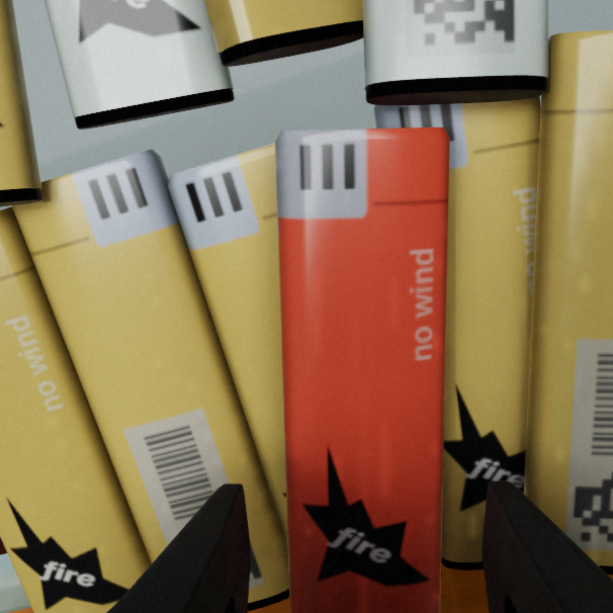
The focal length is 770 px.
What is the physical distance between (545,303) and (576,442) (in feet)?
0.071

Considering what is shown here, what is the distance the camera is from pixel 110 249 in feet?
0.396

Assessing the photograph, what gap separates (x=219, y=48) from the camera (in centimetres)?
10.6

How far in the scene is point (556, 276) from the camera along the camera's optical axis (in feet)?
0.360

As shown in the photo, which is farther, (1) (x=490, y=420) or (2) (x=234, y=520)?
(1) (x=490, y=420)

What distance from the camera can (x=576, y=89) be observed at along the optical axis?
103mm

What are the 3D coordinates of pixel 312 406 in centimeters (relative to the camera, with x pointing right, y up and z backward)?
(0.1, -1.5, -11.4)

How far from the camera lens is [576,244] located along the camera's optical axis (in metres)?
0.108

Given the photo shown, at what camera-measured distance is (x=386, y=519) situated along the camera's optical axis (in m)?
0.118

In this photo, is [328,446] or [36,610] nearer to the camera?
[328,446]

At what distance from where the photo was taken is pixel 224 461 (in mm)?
129

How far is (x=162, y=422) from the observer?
127 millimetres

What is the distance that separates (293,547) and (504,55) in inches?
3.10

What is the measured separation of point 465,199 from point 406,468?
4.2cm

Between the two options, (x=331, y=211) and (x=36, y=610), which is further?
(x=36, y=610)

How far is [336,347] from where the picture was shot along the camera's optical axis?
112mm

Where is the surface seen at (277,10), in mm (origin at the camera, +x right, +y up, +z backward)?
(-4, 39, -103)

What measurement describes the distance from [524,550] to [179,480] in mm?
65

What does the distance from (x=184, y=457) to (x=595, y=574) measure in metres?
0.072

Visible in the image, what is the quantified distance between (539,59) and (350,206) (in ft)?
0.103

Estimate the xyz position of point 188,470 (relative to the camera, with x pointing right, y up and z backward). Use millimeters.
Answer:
(-20, -28, -129)
